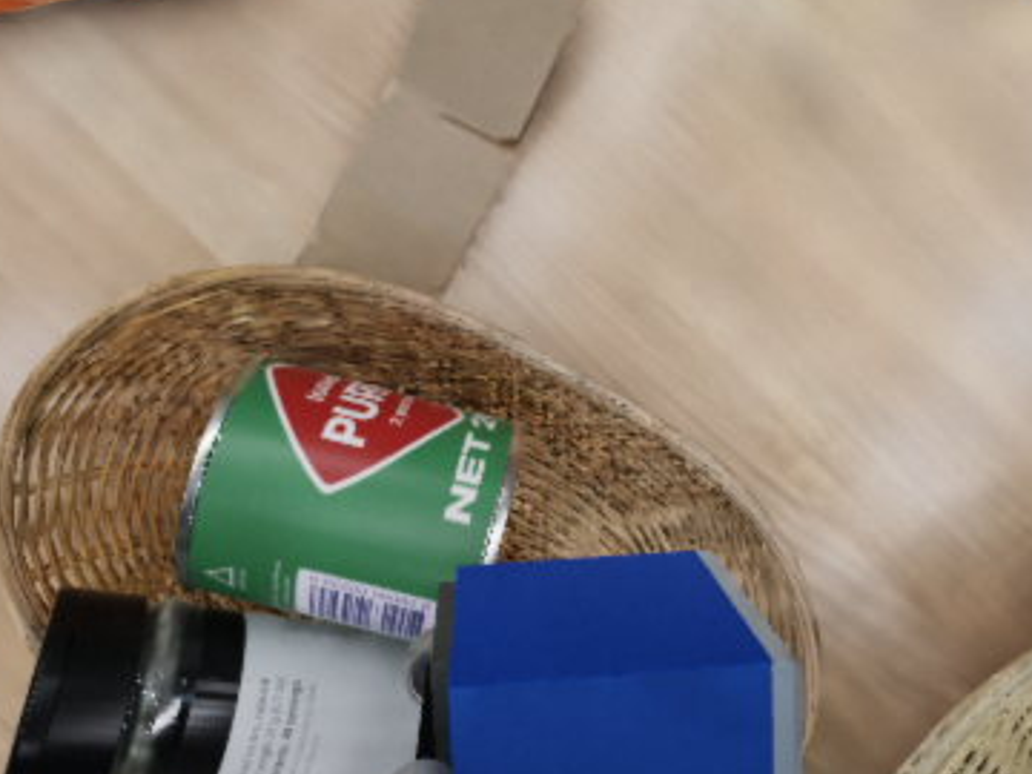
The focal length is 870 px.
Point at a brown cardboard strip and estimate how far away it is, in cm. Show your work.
Location: (440, 141)
Edges: (384, 94), (514, 154)
Size in pixels = sqrt((514 - 384)^2 + (154 - 94)^2) = 143 px
Actual size ≈ 4.3 cm
Depth = focal length * actual size / size in pixels = 870 * 4.3 / 143 = 26.2 cm
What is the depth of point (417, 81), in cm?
25.9
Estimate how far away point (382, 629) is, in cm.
22.2
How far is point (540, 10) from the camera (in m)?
0.248
